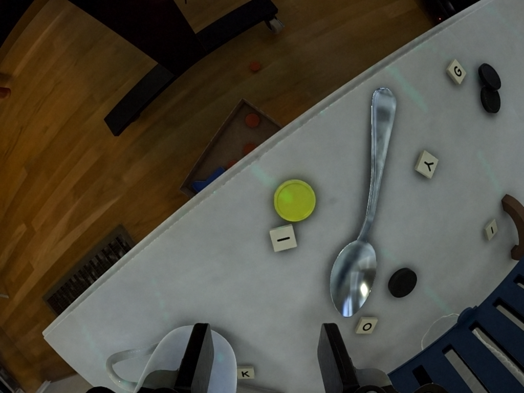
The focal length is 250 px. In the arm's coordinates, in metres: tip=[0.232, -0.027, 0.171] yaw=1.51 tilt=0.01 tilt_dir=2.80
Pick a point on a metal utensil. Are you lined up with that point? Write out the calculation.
Metal utensil: pixel (349, 273)
Going straight down, the gripper lands at: (263, 246)
Error right in the picture ≈ 0.078 m
Error up in the picture ≈ -0.028 m
Picture right, in the arm's axes = (cos(yaw), sin(yaw)) = (cos(1.51), sin(1.51)) = (0.061, 0.998)
Picture up, in the arm's axes = (-sin(yaw), cos(yaw)) = (-0.998, 0.061)
Move = error right × picture right + error up × picture up = 0.078 × (0.061, 0.998) + (-0.028) × (-0.998, 0.061) = (0.033, 0.076) m
Target = tip + move = (0.232, -0.027) + (0.033, 0.076) = (0.265, 0.049) m
Length of the move = √(0.033² + 0.076²) = 0.083 m
Lined up (within 0.02 m)? 0.083 ≥ 0.02, so no
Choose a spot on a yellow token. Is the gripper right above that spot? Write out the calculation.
Yellow token: pixel (287, 199)
Going straight down, the gripper lands at: (263, 246)
Error right in the picture ≈ 0.020 m
Error up in the picture ≈ 0.041 m
Picture right, in the arm's axes = (cos(yaw), sin(yaw)) = (cos(1.51), sin(1.51)) = (0.061, 0.998)
Picture up, in the arm's axes = (-sin(yaw), cos(yaw)) = (-0.998, 0.061)
Move = error right × picture right + error up × picture up = 0.020 × (0.061, 0.998) + 0.041 × (-0.998, 0.061) = (-0.040, 0.022) m
Target = tip + move = (0.232, -0.027) + (-0.040, 0.022) = (0.192, -0.005) m
Length of the move = √((-0.040)² + 0.022²) = 0.046 m
Lined up (within 0.02 m)? 0.046 ≥ 0.02, so no
